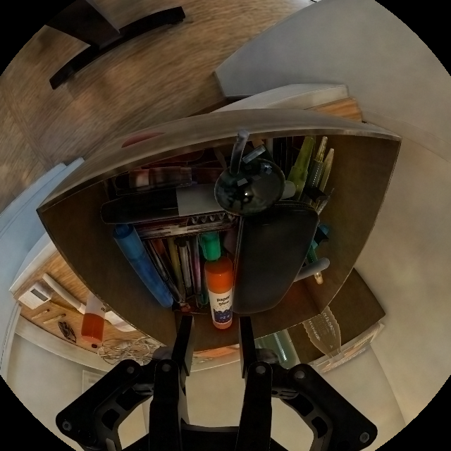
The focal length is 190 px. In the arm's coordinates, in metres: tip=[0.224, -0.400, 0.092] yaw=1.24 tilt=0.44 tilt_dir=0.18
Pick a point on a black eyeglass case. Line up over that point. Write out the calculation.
Black eyeglass case: pixel (270, 277)
Going straight down, the gripper lands at: (201, 251)
Gap right in the image ≈ 0.054 m
Gap up in the image ≈ -0.004 m
Image right, in the arm's axes = (cos(yaw), sin(yaw)) = (cos(1.24), sin(1.24)) = (0.325, 0.946)
Image up, in the arm's axes = (-sin(yaw), cos(yaw)) = (-0.946, 0.325)
Move = gap right × image right + gap up × image up = 0.054 × (0.325, 0.946) + (-0.004) × (-0.946, 0.325) = (0.021, 0.050) m
New position = tip + move = (0.224, -0.400) + (0.021, 0.050) = (0.245, -0.350) m
Length of the move = √(0.021² + 0.050²) = 0.054 m
Lined up before moving (within 0.02 m)? 0.054 ≥ 0.02, so no
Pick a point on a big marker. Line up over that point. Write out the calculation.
Big marker: pixel (158, 199)
Going straight down, the gripper lands at: (201, 251)
Gap right in the image ≈ -0.022 m
Gap up in the image ≈ 0.075 m
Image right, in the arm's axes = (cos(yaw), sin(yaw)) = (cos(1.24), sin(1.24)) = (0.325, 0.946)
Image up, in the arm's axes = (-sin(yaw), cos(yaw)) = (-0.946, 0.325)
Move = gap right × image right + gap up × image up = -0.022 × (0.325, 0.946) + 0.075 × (-0.946, 0.325) = (-0.078, 0.004) m
New position = tip + move = (0.224, -0.400) + (-0.078, 0.004) = (0.146, -0.396) m
Length of the move = √((-0.078)² + 0.004²) = 0.078 m
Lined up before moving (within 0.02 m)? 0.078 ≥ 0.02, so no
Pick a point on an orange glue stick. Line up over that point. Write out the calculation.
Orange glue stick: pixel (220, 305)
Going straight down, the gripper lands at: (201, 251)
Gap right in the image ≈ 0.010 m
Gap up in the image ≈ -0.053 m
Image right, in the arm's axes = (cos(yaw), sin(yaw)) = (cos(1.24), sin(1.24)) = (0.325, 0.946)
Image up, in the arm's axes = (-sin(yaw), cos(yaw)) = (-0.946, 0.325)
Move = gap right × image right + gap up × image up = 0.010 × (0.325, 0.946) + (-0.053) × (-0.946, 0.325) = (0.053, -0.008) m
New position = tip + move = (0.224, -0.400) + (0.053, -0.008) = (0.277, -0.408) m
Length of the move = √(0.053² + (-0.008)²) = 0.054 m
Lined up before moving (within 0.02 m)? 0.054 ≥ 0.02, so no
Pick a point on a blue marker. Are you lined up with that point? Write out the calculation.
Blue marker: pixel (125, 232)
Going straight down, the gripper lands at: (201, 251)
Gap right in the image ≈ -0.050 m
Gap up in the image ≈ 0.055 m
Image right, in the arm's axes = (cos(yaw), sin(yaw)) = (cos(1.24), sin(1.24)) = (0.325, 0.946)
Image up, in the arm's axes = (-sin(yaw), cos(yaw)) = (-0.946, 0.325)
Move = gap right × image right + gap up × image up = -0.050 × (0.325, 0.946) + 0.055 × (-0.946, 0.325) = (-0.068, -0.029) m
New position = tip + move = (0.224, -0.400) + (-0.068, -0.029) = (0.156, -0.429) m
Length of the move = √((-0.068)² + (-0.029)²) = 0.074 m
Lined up (within 0.02 m)? 0.074 ≥ 0.02, so no
